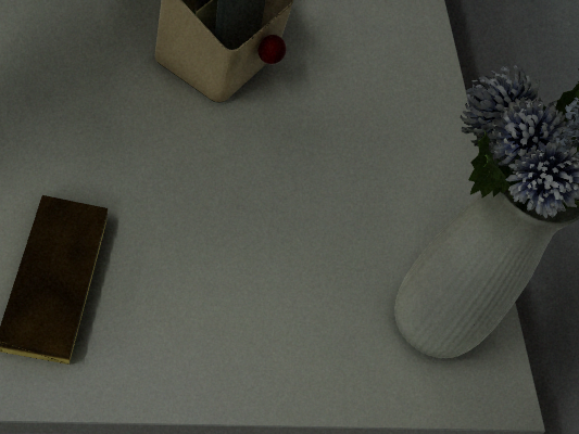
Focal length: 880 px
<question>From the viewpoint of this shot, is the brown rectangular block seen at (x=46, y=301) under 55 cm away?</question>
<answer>No.</answer>
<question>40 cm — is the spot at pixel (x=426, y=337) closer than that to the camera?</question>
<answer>No.</answer>
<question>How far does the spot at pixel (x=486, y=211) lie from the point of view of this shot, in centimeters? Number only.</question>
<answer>70.4</answer>
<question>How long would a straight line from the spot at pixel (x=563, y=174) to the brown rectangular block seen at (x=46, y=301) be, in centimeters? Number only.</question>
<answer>45.2</answer>
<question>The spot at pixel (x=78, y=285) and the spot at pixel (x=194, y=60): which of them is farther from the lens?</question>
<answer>spot at pixel (x=194, y=60)</answer>
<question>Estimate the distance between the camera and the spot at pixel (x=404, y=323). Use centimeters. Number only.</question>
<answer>83.7</answer>
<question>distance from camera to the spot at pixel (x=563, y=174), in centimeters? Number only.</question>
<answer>57.3</answer>
